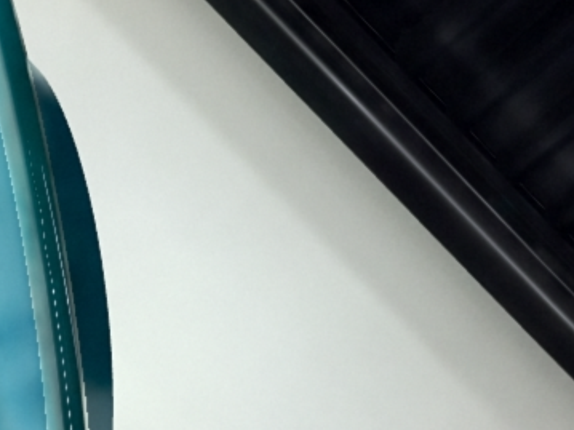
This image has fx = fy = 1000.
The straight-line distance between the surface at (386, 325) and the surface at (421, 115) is 0.066 m.
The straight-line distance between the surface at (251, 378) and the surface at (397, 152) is 0.085 m.
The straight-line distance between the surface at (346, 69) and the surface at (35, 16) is 0.089 m.
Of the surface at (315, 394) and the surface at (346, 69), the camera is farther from the surface at (315, 394).
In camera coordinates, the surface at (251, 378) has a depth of 0.279 m.
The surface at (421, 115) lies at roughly 0.229 m from the camera.
